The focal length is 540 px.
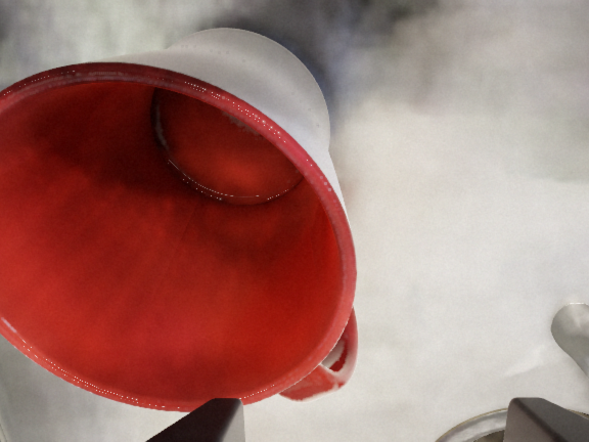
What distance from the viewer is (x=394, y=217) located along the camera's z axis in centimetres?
22.8

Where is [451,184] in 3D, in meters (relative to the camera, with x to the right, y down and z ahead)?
(0.064, -0.015, 0.219)

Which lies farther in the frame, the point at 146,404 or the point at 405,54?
the point at 405,54

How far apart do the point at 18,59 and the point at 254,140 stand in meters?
0.093

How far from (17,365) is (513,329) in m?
0.240

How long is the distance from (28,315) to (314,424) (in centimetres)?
18.6

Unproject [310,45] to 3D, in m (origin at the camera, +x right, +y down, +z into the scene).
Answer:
(0.006, -0.064, 0.198)

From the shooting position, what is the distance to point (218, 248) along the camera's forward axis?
19.4cm

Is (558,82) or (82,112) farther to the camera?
(558,82)

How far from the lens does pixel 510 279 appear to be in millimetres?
238

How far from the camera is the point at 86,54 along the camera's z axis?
208mm

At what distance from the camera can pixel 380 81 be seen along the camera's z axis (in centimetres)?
20.1

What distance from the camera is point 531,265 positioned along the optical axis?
0.765 feet

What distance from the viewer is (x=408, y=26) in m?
0.191

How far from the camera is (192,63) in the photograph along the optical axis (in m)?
0.111

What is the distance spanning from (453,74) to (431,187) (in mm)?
46

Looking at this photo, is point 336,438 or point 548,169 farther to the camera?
point 336,438
